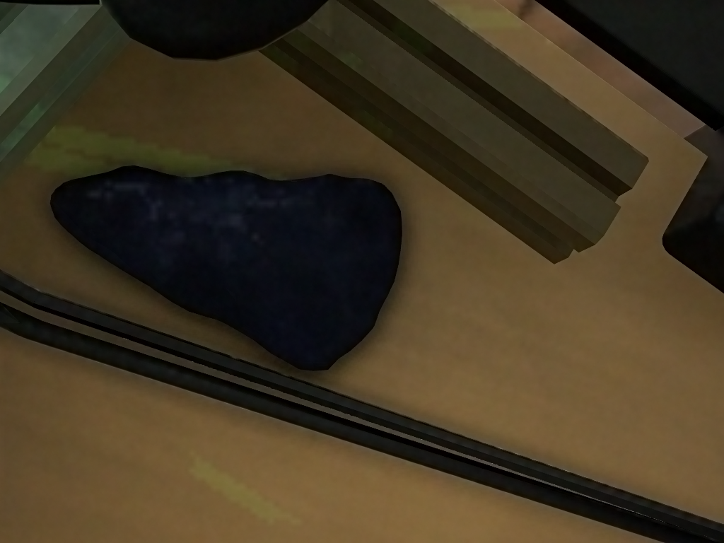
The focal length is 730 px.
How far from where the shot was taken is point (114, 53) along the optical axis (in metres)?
0.255

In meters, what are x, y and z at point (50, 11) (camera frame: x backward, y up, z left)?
(-0.221, 0.079, 0.095)

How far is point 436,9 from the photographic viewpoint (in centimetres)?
24.3

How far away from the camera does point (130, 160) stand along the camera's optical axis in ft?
0.834

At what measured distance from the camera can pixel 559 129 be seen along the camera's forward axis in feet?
0.793

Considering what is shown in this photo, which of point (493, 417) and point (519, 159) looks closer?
point (519, 159)

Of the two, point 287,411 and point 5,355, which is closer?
point 287,411

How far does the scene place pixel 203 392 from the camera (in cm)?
19.7

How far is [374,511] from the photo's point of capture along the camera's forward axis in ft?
0.804

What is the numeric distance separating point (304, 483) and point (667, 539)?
0.114 meters

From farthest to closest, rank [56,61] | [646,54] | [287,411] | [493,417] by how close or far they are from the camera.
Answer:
[646,54]
[493,417]
[56,61]
[287,411]

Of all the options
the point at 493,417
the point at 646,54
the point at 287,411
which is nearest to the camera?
the point at 287,411

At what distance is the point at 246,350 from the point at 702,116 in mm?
210

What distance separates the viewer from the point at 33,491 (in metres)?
0.229

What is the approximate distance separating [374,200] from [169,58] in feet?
0.306

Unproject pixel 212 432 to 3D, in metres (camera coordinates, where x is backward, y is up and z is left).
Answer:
(-0.241, -0.053, 0.050)

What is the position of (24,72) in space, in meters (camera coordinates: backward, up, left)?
(-0.217, 0.059, 0.101)

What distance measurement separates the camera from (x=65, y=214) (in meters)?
0.225

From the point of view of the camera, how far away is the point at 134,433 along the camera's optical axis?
23.7cm

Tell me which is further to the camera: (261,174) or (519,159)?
(261,174)

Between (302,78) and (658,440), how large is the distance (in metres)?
0.185

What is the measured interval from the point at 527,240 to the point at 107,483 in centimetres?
16.6

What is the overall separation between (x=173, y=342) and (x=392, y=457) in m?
0.092
